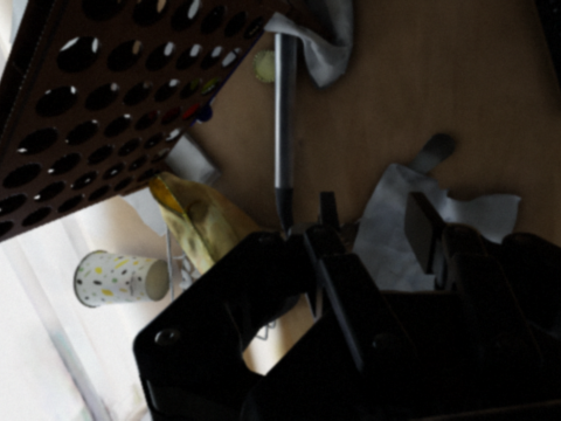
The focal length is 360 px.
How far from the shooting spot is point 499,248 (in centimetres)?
12.0

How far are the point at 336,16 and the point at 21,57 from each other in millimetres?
257

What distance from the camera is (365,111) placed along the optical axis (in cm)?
36.7

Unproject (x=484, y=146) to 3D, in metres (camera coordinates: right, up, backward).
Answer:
(0.197, 0.061, -0.334)

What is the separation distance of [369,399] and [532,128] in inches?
13.47

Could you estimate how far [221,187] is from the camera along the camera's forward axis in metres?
0.476

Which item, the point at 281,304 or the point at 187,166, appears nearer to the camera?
the point at 281,304

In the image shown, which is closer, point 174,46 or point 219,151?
point 174,46

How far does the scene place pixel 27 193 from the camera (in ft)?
0.913

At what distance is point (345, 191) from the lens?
0.408 m

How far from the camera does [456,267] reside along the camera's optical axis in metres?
0.098

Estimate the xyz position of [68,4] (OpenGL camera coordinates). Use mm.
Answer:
(-94, 92, -169)

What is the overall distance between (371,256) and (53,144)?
30.7cm

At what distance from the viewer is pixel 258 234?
0.124m

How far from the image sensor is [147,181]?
1.483 ft

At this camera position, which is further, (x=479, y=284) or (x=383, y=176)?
(x=383, y=176)

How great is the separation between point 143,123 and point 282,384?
314 mm
